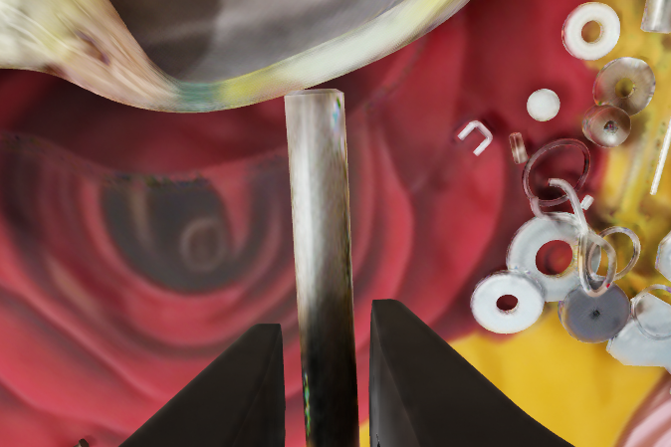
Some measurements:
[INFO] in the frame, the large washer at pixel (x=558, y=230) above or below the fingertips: above
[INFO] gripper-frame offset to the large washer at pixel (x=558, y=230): 6.6 cm to the right, 5.0 cm down, 12.2 cm forward
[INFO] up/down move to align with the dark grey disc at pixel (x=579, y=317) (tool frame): 7.7 cm down
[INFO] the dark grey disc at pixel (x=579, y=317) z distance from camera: 21.6 cm
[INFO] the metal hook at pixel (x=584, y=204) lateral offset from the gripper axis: 7.2 cm to the right
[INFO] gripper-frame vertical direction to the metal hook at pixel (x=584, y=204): down
